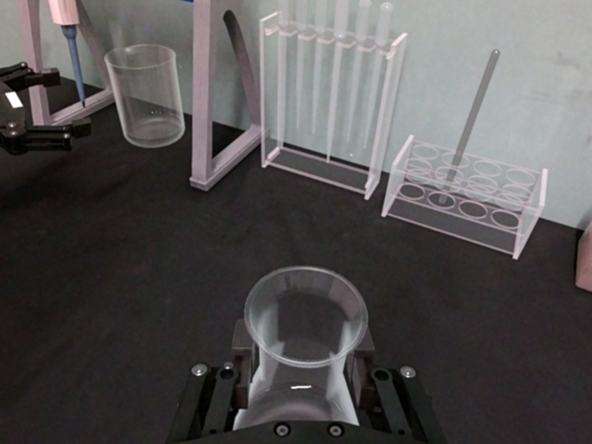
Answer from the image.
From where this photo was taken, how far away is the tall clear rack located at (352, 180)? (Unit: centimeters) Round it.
56 cm

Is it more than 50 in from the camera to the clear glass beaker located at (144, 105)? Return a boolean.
false

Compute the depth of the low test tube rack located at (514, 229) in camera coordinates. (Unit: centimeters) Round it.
46 cm

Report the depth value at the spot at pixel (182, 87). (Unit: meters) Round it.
0.69 m

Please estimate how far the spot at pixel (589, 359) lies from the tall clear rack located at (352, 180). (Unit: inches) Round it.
12 in

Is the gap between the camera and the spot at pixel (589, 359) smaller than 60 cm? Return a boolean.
true

